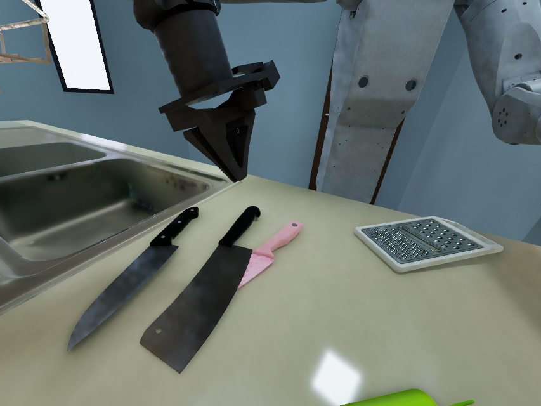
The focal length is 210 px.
[request] Ranking the cleaver near column 224, row 277 and point column 118, row 163 by distance from the camera, which comes out farther?
[A] point column 118, row 163 [B] the cleaver near column 224, row 277
[reply] A
[request] How far into the scene is the pink knife near column 260, row 260, counting from the camera?
[A] 31.5 centimetres [B] 61.9 centimetres [C] 22.4 centimetres [D] 44.1 centimetres
[reply] A
[request] Would point column 134, row 167 be farther from the viewpoint than point column 164, row 354?
[A] No [B] Yes
[reply] B
[request] What's the z-distance of point column 133, row 194 from the camera?
[A] 76.4 centimetres [B] 140.5 centimetres
[reply] A
[request] Let me know the depth of point column 104, row 216.
[A] 98.5 centimetres [B] 49.2 centimetres [C] 69.6 centimetres
[reply] C
